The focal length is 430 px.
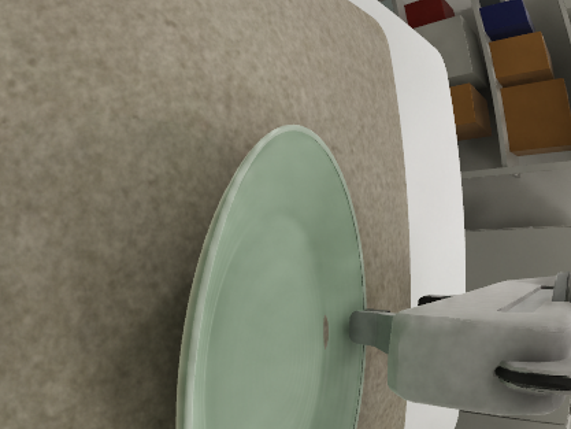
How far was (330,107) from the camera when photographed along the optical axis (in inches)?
9.42

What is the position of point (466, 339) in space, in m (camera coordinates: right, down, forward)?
(0.067, 0.043, 0.144)

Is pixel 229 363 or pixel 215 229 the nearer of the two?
pixel 215 229

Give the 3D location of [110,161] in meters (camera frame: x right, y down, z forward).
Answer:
(-0.058, -0.019, 0.136)

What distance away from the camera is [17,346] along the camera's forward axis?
0.349 ft

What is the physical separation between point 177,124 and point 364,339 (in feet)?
0.480

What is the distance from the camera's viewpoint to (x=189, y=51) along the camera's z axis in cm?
16.6

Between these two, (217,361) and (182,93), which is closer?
(217,361)

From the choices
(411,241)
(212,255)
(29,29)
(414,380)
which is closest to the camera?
(212,255)

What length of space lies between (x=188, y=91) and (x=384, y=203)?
15.9 centimetres

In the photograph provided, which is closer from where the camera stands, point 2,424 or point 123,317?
point 2,424

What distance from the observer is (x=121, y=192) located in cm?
13.9

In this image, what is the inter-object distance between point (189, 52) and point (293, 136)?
0.192 ft

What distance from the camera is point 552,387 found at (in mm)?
116

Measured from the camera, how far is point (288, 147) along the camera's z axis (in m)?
0.151

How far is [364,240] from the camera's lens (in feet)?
0.838

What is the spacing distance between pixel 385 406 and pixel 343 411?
0.069 metres

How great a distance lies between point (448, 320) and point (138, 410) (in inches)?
4.61

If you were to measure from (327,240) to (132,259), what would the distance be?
0.343ft

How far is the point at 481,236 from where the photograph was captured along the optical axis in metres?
1.709

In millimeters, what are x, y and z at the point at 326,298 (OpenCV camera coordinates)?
(22, 43, 221)

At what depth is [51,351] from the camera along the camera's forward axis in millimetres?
114

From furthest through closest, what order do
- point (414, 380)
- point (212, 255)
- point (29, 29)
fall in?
point (414, 380) → point (29, 29) → point (212, 255)
